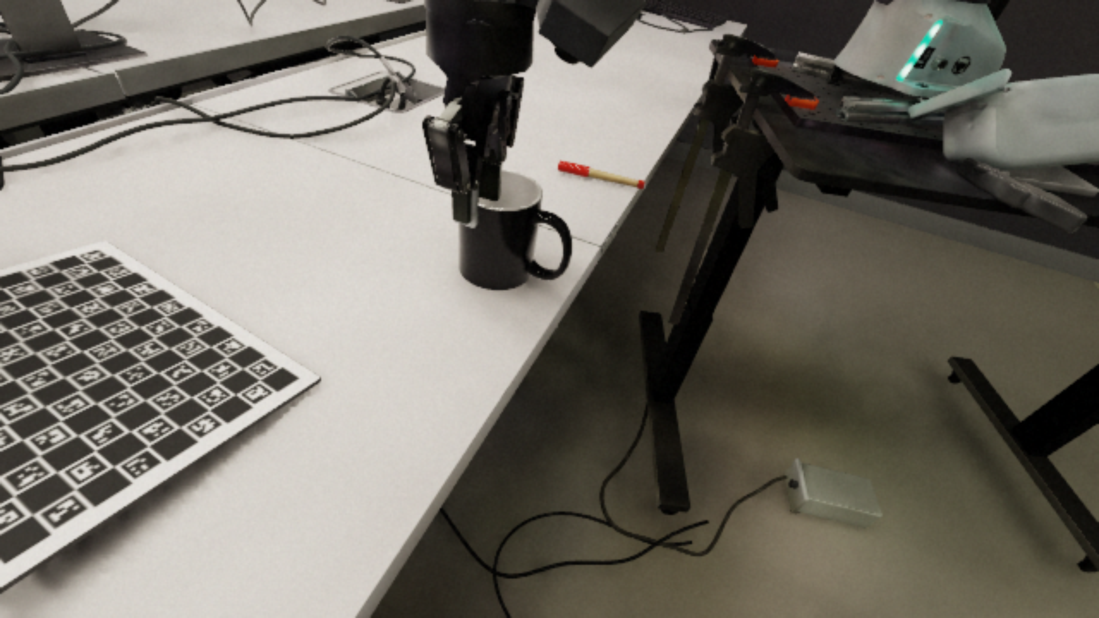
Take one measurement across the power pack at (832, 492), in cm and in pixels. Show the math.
True span: about 11.7 cm
Edges: (827, 518), (837, 470)
Apparent span = sqrt((837 - 827)^2 + (518 - 470)^2) = 49 px
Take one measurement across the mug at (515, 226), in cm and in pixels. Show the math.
True span: about 12.0 cm
Edges: (515, 171), (515, 287)
Apparent span = 287 - 171 = 116 px
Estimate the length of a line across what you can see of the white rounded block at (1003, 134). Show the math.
True span: about 14.6 cm
Edges: (1003, 68), (1003, 202)
Apparent span = 202 - 68 = 134 px
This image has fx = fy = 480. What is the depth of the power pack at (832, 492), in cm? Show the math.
Depth = focal length * true span / apparent span = 480 * 11.7 / 49 = 114.6 cm
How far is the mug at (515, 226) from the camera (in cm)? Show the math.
Depth = focal length * true span / apparent span = 480 * 12.0 / 116 = 49.7 cm
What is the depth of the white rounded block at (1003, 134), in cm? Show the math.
Depth = focal length * true span / apparent span = 480 * 14.6 / 134 = 52.3 cm
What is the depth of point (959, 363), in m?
1.511
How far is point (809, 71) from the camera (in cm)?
80.9
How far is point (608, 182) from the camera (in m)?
0.720
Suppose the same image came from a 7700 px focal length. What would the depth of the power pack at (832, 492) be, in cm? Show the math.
Depth = focal length * true span / apparent span = 7700 * 11.7 / 49 = 1838.6 cm
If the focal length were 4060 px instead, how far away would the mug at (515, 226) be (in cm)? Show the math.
Depth = focal length * true span / apparent span = 4060 * 12.0 / 116 = 420.0 cm
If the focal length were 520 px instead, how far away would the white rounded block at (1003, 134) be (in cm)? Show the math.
Depth = focal length * true span / apparent span = 520 * 14.6 / 134 = 56.7 cm
